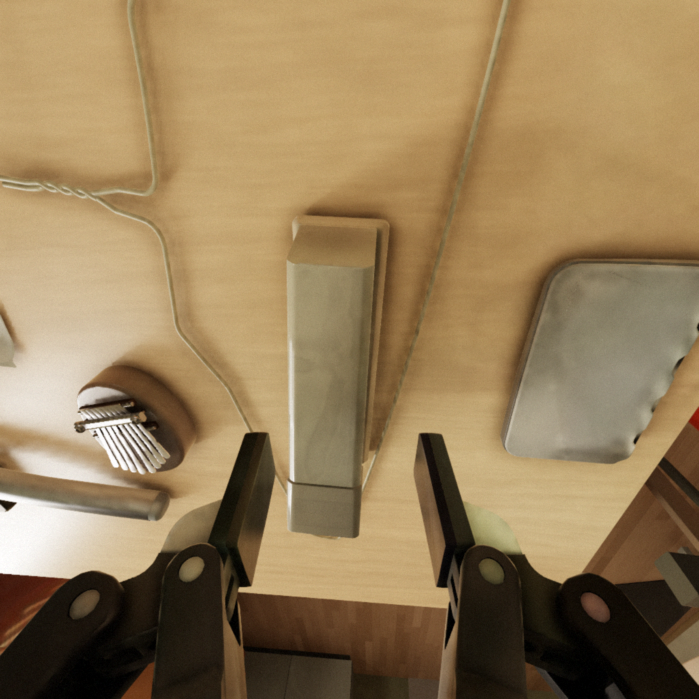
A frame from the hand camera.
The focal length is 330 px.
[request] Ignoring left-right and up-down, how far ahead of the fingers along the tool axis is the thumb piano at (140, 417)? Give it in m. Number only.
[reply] 0.044
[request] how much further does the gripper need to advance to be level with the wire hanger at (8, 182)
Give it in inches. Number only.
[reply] 2.5
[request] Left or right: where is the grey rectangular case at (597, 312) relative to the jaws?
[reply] right
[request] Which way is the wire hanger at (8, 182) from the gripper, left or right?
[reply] left
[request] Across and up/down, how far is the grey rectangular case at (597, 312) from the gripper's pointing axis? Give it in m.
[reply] right by 0.105 and up by 0.032
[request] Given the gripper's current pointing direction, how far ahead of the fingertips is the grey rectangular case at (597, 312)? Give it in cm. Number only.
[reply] 4.2
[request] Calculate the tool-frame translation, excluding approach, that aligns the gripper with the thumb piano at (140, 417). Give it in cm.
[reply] left by 10.6 and down by 2.9
